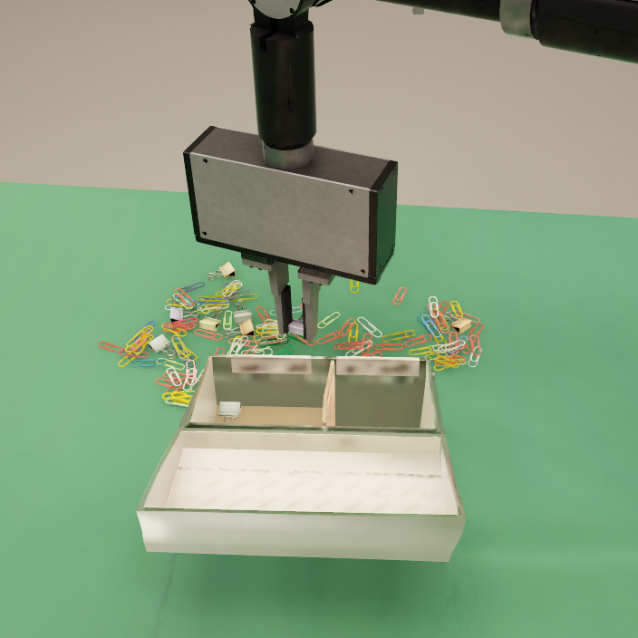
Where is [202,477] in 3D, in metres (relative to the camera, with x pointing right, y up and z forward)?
(-0.075, -0.101, 0.566)

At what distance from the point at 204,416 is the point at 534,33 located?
0.35 m

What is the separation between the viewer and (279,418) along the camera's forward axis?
69.4 cm

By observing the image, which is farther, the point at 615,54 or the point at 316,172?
the point at 316,172

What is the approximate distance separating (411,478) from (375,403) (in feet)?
0.46

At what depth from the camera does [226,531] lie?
49.2 cm

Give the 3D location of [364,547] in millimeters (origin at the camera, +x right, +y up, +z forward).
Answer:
(26, -128, 500)

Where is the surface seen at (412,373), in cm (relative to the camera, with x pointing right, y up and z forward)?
(7.2, -4.2, 67.3)

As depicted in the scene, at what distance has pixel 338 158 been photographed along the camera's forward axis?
624 mm

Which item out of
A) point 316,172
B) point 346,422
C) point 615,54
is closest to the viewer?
point 615,54

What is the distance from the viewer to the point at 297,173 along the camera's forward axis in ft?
2.00

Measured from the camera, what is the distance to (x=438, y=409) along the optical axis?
615 mm

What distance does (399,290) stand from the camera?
857 mm

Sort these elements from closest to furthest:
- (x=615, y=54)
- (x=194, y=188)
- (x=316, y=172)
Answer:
(x=615, y=54)
(x=316, y=172)
(x=194, y=188)

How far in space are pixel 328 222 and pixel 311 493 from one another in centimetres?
19.2

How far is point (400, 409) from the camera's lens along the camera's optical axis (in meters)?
0.70

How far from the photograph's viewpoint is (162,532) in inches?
19.56

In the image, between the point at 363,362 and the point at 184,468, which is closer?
the point at 184,468

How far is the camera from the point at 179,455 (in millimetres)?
578

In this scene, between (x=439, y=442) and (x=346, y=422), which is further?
(x=346, y=422)

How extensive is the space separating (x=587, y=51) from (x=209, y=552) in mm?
354

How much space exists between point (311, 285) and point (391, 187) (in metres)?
0.11

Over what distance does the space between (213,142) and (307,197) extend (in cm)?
8.9
